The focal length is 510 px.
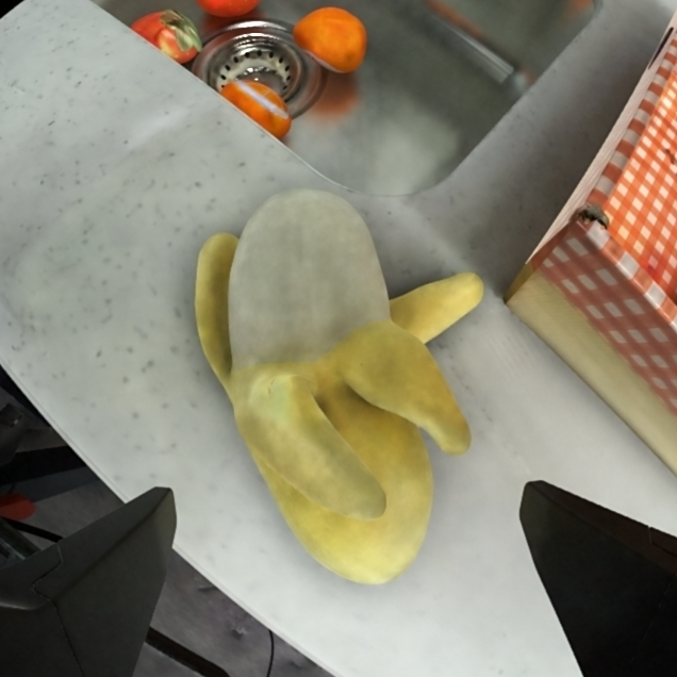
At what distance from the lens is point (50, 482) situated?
54.5 centimetres

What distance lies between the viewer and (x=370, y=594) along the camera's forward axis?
179 mm

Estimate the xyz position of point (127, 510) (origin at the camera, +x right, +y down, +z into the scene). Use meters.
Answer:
(-0.041, 0.035, 0.091)

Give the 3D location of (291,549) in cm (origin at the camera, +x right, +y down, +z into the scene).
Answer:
(-1.7, 7.9, 17.9)

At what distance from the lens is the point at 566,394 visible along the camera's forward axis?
20.2cm

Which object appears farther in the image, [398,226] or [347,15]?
[347,15]

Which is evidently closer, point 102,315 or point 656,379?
point 656,379

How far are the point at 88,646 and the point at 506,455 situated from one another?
16.8 cm

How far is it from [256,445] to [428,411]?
1.75 inches

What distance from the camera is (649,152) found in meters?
0.224

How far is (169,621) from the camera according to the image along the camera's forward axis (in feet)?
3.077

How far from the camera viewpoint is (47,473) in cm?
52.7

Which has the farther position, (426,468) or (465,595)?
(465,595)

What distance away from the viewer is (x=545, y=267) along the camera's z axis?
13.8cm

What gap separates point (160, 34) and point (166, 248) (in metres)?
0.252

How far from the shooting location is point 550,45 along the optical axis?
0.342 m
